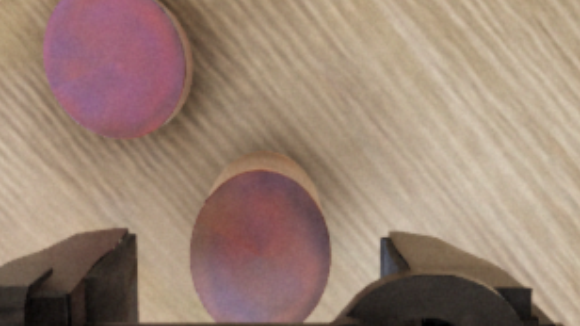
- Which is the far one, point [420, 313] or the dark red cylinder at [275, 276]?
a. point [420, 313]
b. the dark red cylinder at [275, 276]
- b
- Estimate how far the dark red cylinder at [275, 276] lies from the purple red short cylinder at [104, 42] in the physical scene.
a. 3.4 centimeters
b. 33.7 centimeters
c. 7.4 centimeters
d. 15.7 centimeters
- c
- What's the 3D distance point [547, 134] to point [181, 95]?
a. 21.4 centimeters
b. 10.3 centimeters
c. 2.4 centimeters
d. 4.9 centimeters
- b
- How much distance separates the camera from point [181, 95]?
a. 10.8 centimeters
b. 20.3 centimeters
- b
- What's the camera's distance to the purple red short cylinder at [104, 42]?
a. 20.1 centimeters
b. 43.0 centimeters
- a
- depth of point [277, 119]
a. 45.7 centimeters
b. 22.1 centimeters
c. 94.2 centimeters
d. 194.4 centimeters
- b
